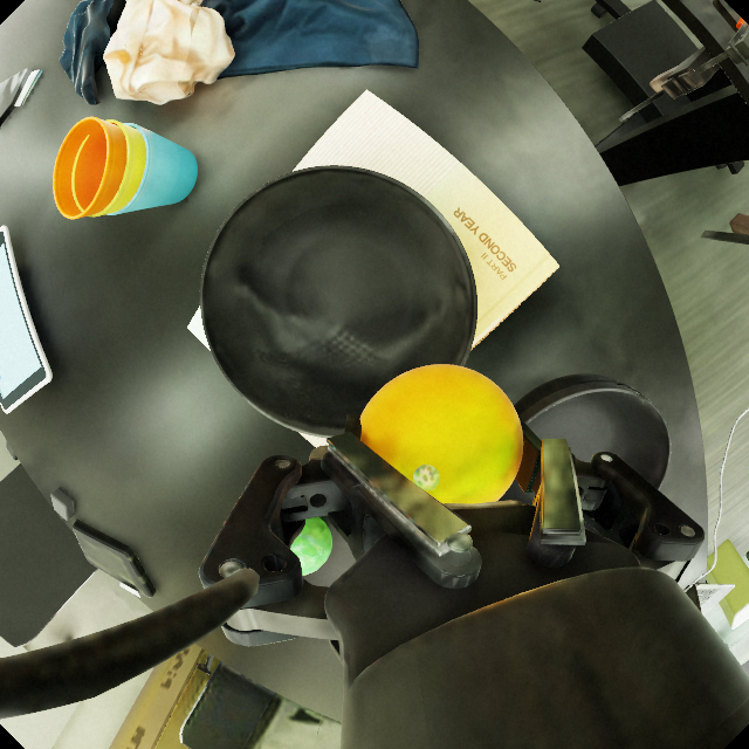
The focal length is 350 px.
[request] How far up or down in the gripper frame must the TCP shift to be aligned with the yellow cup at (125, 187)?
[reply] up by 15.1cm
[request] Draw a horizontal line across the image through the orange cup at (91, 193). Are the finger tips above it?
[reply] no
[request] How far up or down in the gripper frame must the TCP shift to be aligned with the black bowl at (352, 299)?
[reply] up by 5.6cm
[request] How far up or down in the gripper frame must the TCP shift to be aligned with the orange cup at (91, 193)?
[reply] up by 16.3cm
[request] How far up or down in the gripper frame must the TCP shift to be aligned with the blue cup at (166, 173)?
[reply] up by 16.8cm
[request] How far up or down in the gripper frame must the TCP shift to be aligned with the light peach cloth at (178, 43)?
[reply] up by 29.7cm
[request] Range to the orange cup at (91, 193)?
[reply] 20.2cm
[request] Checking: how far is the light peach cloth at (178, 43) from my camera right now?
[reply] 17.2cm
